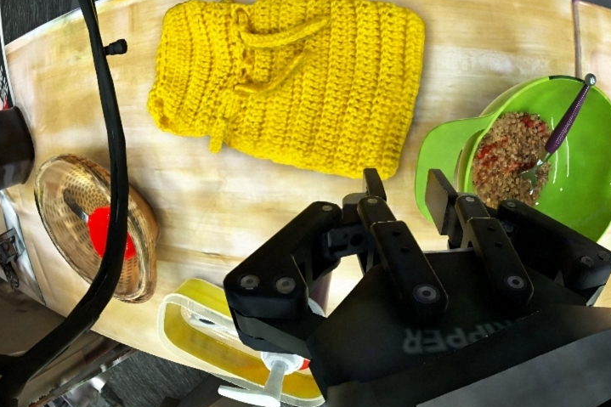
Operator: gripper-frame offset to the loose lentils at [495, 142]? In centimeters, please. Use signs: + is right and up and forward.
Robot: 12.4, -1.0, 11.8
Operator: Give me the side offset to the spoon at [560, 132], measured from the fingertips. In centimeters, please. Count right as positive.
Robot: 16.6
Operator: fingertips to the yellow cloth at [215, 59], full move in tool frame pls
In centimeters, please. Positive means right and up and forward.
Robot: -16.1, 6.9, 14.7
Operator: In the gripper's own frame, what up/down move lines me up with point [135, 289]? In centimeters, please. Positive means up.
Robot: -17.1
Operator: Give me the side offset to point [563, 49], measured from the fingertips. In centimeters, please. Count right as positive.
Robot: 22.4
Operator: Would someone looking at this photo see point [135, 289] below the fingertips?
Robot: yes
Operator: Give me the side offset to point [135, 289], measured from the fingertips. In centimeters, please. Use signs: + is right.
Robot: -27.4
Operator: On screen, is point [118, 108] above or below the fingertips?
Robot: above
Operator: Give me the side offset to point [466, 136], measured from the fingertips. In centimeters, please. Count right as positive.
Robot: 6.1
